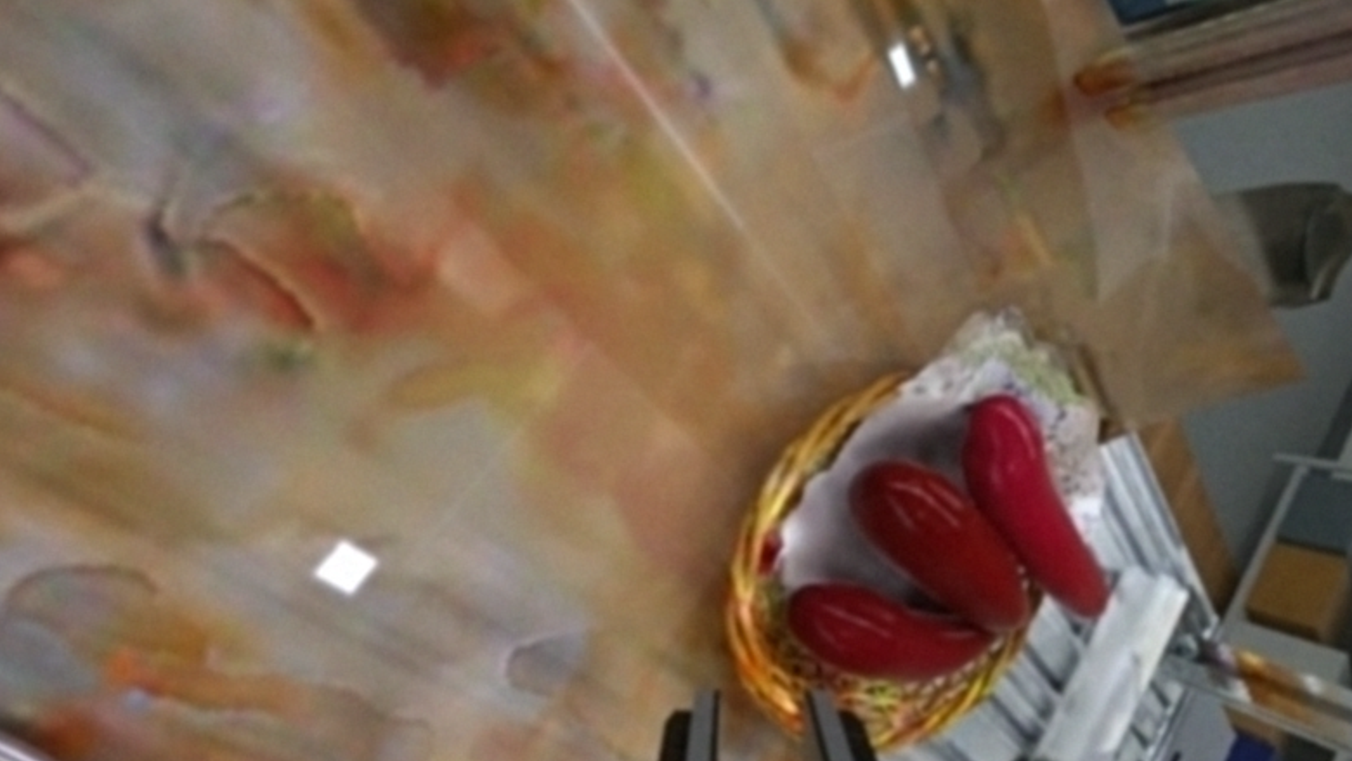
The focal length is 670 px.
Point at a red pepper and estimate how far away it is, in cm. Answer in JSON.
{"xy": [933, 559], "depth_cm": 27.2}
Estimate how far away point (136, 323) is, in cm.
16.2
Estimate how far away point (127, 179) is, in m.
0.16
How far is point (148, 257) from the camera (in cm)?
16.1
